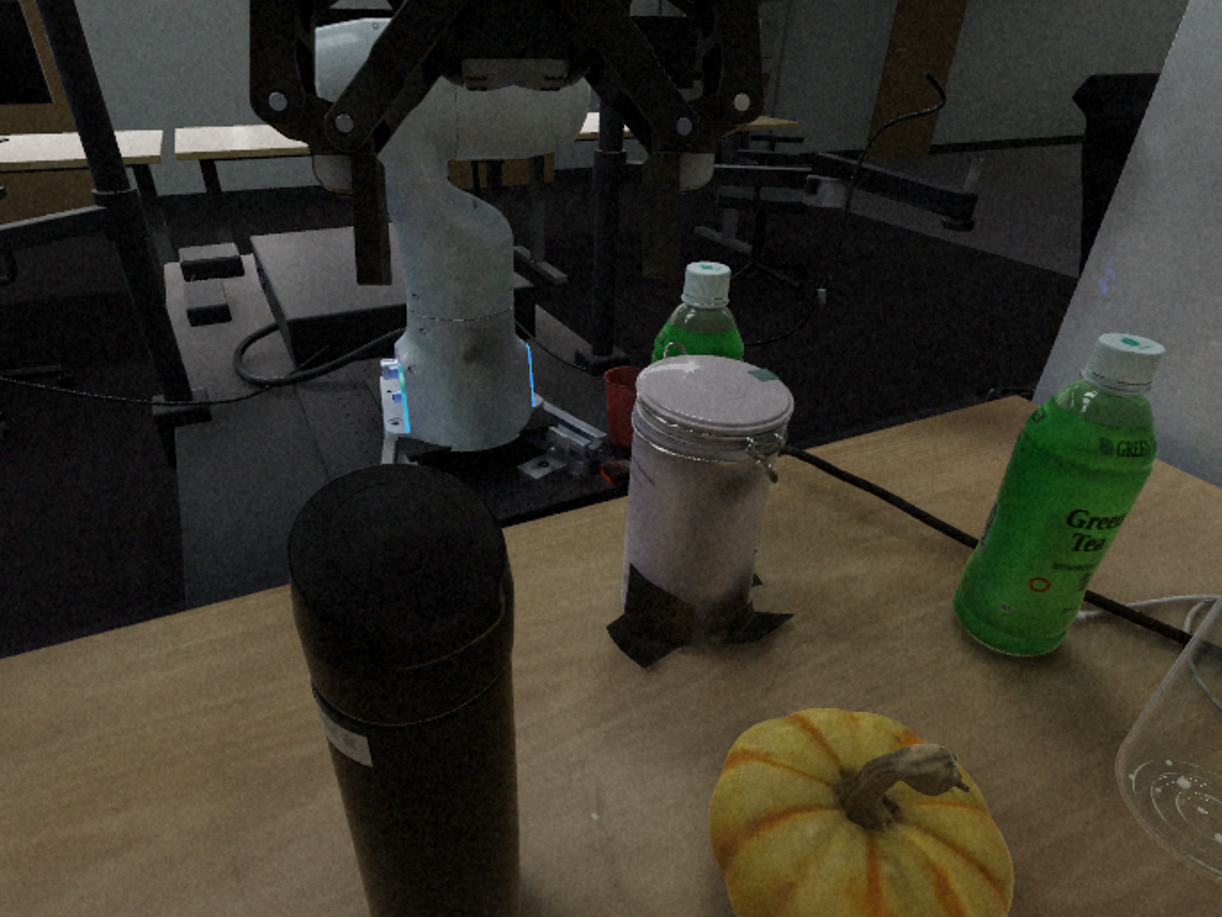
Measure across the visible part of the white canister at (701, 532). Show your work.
Actual size ≈ 8.5 cm
Edge pixels: (626, 515), (759, 546)
Apparent size = √((759 - 626)² + (546 - 515)²) = 137 px
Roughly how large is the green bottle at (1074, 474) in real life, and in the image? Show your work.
Actual size ≈ 18.3 cm
Edge pixels: (988, 647), (1121, 381)
Apparent size = √((1121 - 988)² + (647 - 381)²) = 297 px
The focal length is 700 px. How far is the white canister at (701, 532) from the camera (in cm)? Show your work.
Distance from the camera = focal length · actual size / apparent size = 700 · 8.5 / 137 = 43.4 cm
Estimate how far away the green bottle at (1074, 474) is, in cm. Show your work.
Distance from the camera = focal length · actual size / apparent size = 700 · 18.3 / 297 = 43.1 cm
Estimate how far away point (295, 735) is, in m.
0.402
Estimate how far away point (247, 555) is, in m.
0.680
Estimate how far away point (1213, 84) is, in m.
0.604
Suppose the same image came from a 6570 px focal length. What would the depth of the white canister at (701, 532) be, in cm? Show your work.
Distance from the camera = focal length · actual size / apparent size = 6570 · 8.5 / 137 = 407.6 cm
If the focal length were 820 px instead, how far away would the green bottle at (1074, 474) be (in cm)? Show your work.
Distance from the camera = focal length · actual size / apparent size = 820 · 18.3 / 297 = 50.5 cm
